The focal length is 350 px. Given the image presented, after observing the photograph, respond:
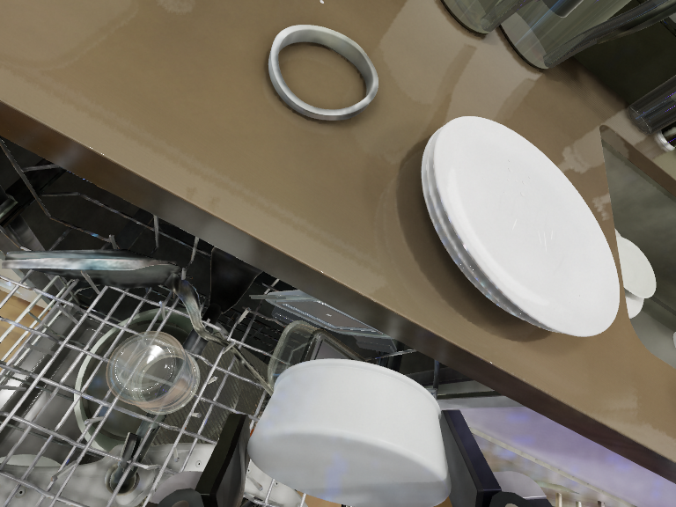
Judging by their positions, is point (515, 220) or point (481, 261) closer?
point (481, 261)

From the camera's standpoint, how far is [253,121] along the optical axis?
0.805ft

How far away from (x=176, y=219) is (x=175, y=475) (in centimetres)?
15.8

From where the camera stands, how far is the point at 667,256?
2.330 feet

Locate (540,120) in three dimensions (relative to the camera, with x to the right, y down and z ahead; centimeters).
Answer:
(26.1, -17.2, 44.6)

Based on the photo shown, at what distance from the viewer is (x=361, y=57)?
0.31m

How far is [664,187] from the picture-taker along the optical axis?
595 millimetres

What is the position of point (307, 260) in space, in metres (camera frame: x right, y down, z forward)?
(-0.019, 0.004, 0.220)

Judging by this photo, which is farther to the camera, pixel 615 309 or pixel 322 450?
pixel 615 309

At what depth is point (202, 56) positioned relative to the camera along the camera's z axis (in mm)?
249

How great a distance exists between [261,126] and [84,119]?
0.10m

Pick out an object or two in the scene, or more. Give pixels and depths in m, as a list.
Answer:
- white plate [522, 189]: 0.312 m
- shiny metal utensil [135, 275]: 0.435 m
- ring [329, 35]: 0.303 m
- small white ramekin [353, 446]: 0.104 m
- dishwasher rack [116, 484]: 0.373 m
- clear glass [150, 378]: 0.296 m

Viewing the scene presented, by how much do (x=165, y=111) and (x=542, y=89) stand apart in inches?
19.80

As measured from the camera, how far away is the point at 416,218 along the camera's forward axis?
0.28 m

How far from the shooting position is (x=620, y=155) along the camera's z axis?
0.58 m

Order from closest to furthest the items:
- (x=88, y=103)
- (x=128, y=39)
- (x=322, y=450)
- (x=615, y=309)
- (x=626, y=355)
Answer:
(x=322, y=450), (x=88, y=103), (x=128, y=39), (x=615, y=309), (x=626, y=355)

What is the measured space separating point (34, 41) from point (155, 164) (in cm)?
9.8

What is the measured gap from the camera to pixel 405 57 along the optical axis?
0.37 meters
